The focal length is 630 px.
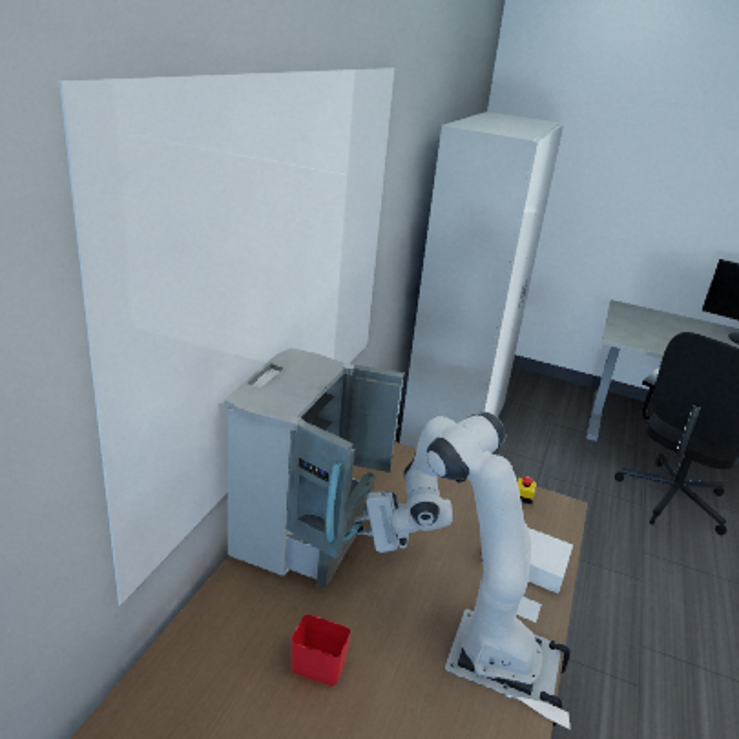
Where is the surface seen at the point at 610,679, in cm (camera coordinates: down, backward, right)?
(125.8, -261.0, 98.3)

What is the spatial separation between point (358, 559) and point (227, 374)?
0.743 metres

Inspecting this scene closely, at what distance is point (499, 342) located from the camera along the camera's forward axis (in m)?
3.226

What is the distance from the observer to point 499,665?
1.737 m

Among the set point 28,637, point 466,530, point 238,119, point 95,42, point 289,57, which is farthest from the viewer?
point 466,530

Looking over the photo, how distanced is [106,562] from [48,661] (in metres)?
0.217

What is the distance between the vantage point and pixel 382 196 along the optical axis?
8.713ft

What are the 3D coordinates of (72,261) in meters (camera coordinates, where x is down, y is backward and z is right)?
(-0.199, -1.182, -0.544)

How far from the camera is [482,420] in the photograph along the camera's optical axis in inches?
62.08

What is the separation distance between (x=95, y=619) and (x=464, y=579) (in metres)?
1.057

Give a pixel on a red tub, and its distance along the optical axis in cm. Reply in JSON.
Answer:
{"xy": [309, 654], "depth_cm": 165.8}

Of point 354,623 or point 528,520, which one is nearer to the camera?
point 354,623

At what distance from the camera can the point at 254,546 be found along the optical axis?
1968 mm

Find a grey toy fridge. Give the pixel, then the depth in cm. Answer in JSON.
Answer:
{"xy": [353, 405], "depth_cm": 204.4}

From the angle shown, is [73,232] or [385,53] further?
[385,53]

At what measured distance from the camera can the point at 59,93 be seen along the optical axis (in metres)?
1.052

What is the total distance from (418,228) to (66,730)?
255.4cm

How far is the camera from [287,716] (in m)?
1.620

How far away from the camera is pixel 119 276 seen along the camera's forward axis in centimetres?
130.0
